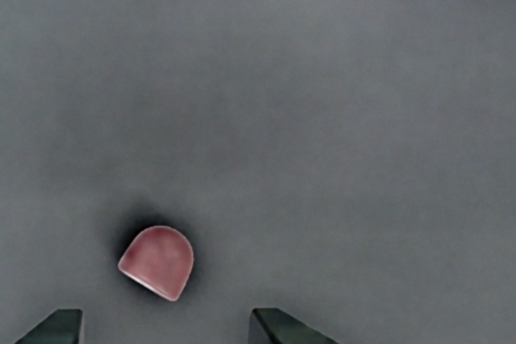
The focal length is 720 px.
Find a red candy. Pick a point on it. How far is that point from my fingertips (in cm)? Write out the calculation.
Where the fingertips would meet: at (166, 341), depth ≈ 11.0 cm
Red candy: at (169, 264), depth ≈ 13.1 cm
Forward = object depth − fingertip depth = 13.1 − 11.0 = 2.1 cm
Right of the fingertips ≈ 0.1 cm
Down from the fingertips ≈ -0.9 cm
Straight-line distance = √(forward² + right² + down²) = √(2.1² + 0.1² + (-0.9)²) = 2.3 cm
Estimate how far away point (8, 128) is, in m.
0.142
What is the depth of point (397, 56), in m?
0.148
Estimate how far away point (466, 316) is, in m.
0.147
